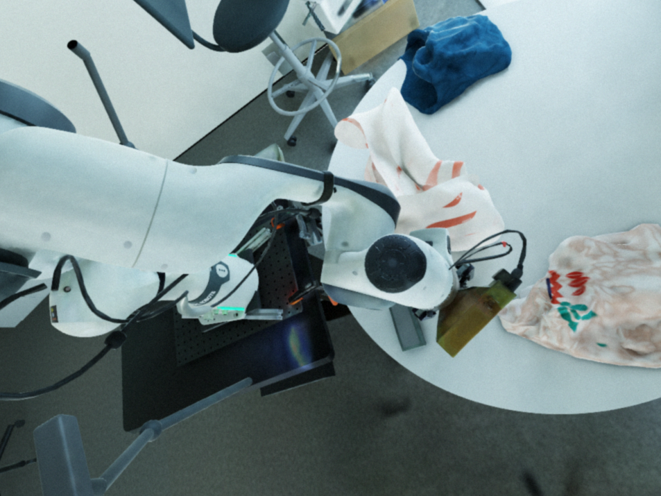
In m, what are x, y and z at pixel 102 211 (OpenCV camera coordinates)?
(-0.174, -0.028, 0.278)

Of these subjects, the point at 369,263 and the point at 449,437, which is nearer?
the point at 369,263

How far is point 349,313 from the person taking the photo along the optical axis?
1.506 m

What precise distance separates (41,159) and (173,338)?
0.907 metres

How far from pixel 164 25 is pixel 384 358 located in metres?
1.641

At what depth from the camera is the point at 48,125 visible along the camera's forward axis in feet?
1.135

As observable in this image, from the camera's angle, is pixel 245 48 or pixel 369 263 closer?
pixel 369 263

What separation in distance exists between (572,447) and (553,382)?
80.2 cm

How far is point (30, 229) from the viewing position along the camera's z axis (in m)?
0.275

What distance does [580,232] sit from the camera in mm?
607

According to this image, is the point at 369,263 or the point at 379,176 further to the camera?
the point at 379,176

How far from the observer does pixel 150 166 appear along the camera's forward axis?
303 mm

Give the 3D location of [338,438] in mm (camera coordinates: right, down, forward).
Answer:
(54, 896, 1533)

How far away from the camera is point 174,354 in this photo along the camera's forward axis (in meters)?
1.046

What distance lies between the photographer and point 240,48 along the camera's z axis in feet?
4.804

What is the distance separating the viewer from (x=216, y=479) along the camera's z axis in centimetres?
183.7

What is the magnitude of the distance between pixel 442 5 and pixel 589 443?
88.97 inches
